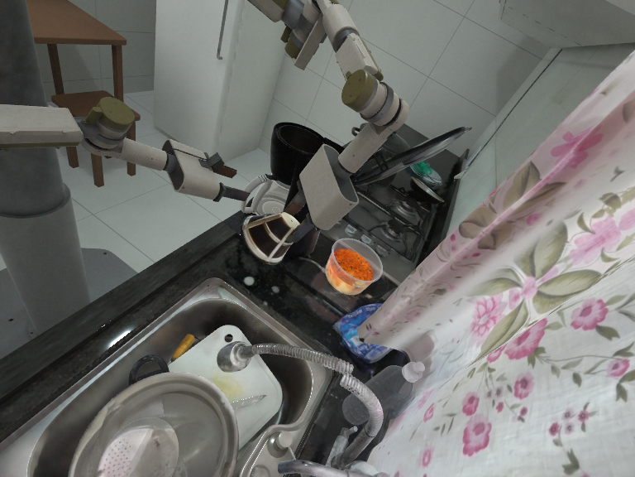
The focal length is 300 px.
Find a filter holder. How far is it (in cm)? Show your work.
Pixel: (273, 235)
Endpoints: (243, 217), (289, 246)
Apparent size = sqrt((289 - 243)**2 + (246 - 217)**2) = 54 px
True size ~ 11.7 cm
Depth = focal length * true size / apparent size = 300 * 11.7 / 54 = 65.0 cm
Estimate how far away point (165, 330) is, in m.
0.70
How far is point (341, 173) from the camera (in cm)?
53.8
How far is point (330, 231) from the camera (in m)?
1.03
